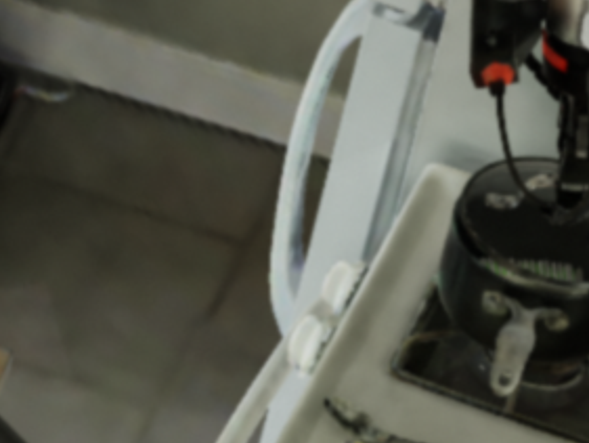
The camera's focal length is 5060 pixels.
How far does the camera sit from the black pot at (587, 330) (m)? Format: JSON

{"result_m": 4.20}

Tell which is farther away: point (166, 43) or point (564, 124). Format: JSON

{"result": "point (166, 43)"}

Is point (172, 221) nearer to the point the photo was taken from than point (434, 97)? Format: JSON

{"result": false}

